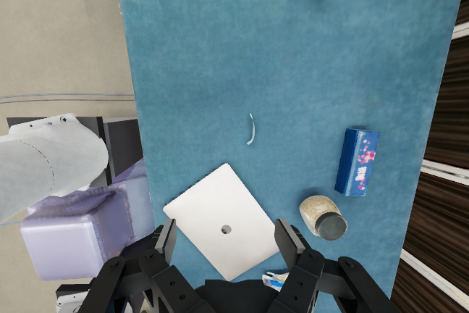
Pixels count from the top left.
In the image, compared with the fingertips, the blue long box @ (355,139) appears higher.
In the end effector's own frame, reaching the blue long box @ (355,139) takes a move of 31.8 centimeters to the right, 3.4 centimeters up and 27.5 centimeters forward.
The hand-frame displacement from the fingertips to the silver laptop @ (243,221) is 7.3 centimeters to the right, 19.0 centimeters down and 29.3 centimeters forward.
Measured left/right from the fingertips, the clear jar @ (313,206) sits 22.8 centimeters to the right.
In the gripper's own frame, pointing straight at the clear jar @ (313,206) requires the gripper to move down.
